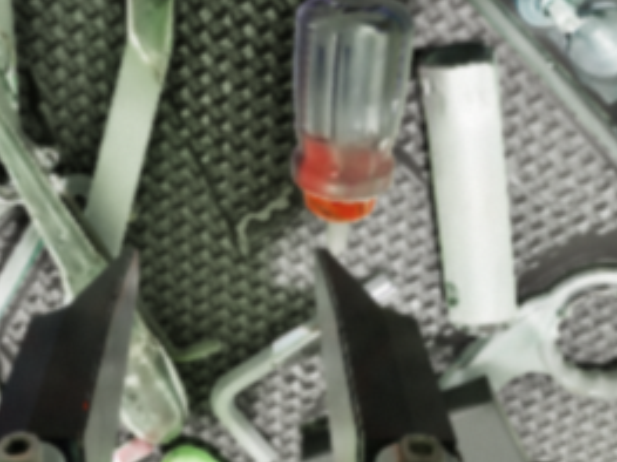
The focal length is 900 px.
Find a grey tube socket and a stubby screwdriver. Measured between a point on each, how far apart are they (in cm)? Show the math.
Grey tube socket: pixel (449, 73), depth ≈ 20.1 cm
Stubby screwdriver: pixel (329, 62), depth ≈ 19.4 cm
Offset across the image ≈ 2.8 cm
Depth offset = 20.1 - 19.4 = 0.7 cm
Total distance = √(offset across the image² + depth offset²) = √(2.8² + 0.7²) = 2.9 cm
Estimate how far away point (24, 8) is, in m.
0.218
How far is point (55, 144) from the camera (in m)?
0.231
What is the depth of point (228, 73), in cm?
22.2
